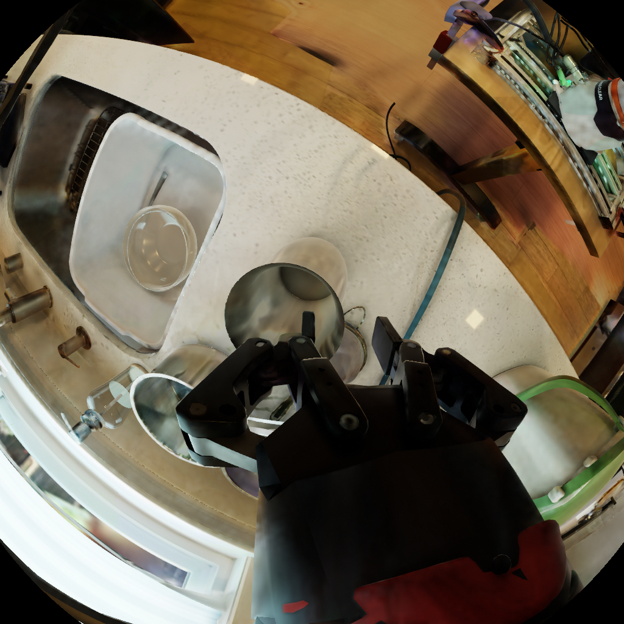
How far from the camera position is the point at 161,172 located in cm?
49.6

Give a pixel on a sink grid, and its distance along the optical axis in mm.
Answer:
(108, 122), 450 mm

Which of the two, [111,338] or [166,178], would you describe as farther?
[166,178]

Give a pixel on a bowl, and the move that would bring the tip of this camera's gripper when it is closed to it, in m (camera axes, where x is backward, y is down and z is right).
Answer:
(158,235), offset (-0.377, -0.193, -0.389)

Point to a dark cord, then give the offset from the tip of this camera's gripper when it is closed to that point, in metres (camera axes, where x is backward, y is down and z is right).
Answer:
[424, 303], offset (-0.121, -0.019, 0.111)

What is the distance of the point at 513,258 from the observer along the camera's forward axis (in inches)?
42.79

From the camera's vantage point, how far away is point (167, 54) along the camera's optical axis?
21.9cm

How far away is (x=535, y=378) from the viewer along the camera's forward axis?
0.934 ft

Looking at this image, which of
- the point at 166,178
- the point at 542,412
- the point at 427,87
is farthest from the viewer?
the point at 427,87

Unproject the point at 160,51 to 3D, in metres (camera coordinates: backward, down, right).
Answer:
(-0.216, -0.394, -0.229)

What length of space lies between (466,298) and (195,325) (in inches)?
14.94

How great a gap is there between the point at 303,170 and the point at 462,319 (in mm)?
274

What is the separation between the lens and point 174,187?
510mm

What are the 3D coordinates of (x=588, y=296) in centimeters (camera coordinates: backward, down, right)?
(-106.0, -10.0, 178.5)

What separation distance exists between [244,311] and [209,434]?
129 millimetres

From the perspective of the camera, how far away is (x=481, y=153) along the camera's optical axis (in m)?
0.934

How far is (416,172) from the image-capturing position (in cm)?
102.4

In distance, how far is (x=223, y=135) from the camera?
0.881ft

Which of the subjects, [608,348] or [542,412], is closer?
[542,412]

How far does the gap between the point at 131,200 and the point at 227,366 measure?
61.4 centimetres

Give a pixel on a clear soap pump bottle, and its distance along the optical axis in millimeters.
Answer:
[102,407], 300 millimeters
